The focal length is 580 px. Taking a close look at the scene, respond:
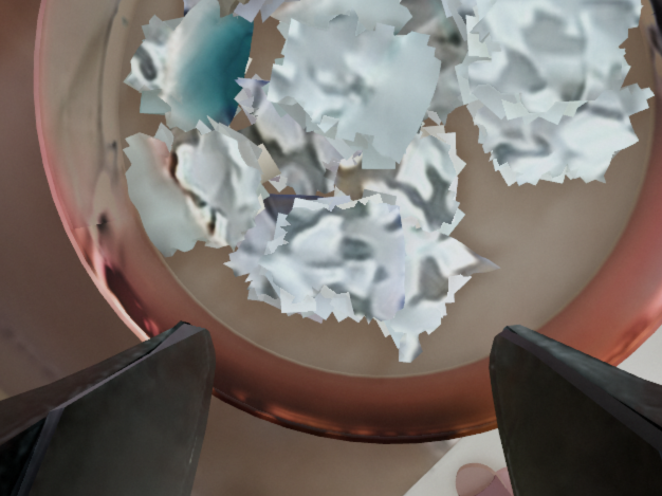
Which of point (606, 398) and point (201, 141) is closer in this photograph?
point (606, 398)

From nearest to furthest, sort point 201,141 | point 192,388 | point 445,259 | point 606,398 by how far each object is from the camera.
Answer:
1. point 606,398
2. point 192,388
3. point 201,141
4. point 445,259

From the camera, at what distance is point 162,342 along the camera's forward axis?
0.09 m

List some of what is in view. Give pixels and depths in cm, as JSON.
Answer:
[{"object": "pink slippers", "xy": [476, 482], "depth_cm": 109.3}]

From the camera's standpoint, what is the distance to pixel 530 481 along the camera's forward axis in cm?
8.8

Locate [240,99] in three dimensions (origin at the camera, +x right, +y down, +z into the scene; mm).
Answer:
(-43, -70, 280)

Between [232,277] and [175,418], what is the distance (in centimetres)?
22.3

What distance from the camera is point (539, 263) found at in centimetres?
30.6

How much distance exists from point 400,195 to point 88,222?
145mm

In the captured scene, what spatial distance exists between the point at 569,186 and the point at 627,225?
0.04m

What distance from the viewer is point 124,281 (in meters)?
0.26

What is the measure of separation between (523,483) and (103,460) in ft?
0.21

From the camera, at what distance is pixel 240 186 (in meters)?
0.27

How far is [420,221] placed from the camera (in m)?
0.29

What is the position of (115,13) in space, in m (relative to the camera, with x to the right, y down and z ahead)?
(-0.101, -0.110, 0.278)

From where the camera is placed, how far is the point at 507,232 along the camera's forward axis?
30.4cm

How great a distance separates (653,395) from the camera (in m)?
0.06

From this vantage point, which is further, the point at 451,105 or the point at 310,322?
the point at 310,322
